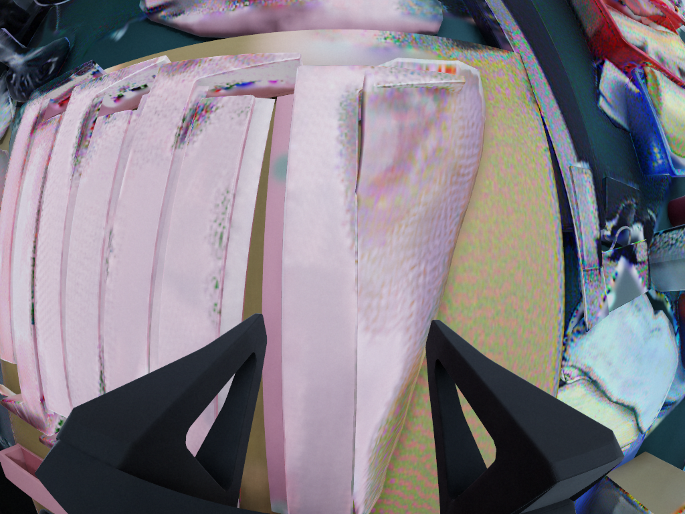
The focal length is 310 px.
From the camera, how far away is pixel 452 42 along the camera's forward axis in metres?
0.207

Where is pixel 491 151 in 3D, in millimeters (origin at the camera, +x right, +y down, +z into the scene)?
(106, -75, 193)

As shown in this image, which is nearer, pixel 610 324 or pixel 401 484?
pixel 401 484

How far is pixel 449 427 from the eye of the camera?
84 millimetres

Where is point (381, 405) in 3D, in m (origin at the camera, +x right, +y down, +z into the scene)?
(0.022, 0.081, 0.155)

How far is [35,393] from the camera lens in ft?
0.474

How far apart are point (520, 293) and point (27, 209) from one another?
0.390m

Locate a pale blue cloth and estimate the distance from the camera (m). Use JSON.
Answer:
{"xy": [633, 333], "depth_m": 0.237}

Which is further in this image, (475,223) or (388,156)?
(475,223)

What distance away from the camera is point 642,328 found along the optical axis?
237 mm

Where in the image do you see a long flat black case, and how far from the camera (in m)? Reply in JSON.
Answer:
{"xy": [569, 104], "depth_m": 0.260}

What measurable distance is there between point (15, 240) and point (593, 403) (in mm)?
608

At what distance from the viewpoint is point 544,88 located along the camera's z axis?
260mm

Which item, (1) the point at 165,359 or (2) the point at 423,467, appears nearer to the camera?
(1) the point at 165,359

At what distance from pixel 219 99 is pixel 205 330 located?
136 mm

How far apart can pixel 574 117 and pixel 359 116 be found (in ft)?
0.886

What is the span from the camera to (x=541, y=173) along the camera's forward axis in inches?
7.46

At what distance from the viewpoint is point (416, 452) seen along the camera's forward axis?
0.175m

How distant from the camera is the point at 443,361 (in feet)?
0.292
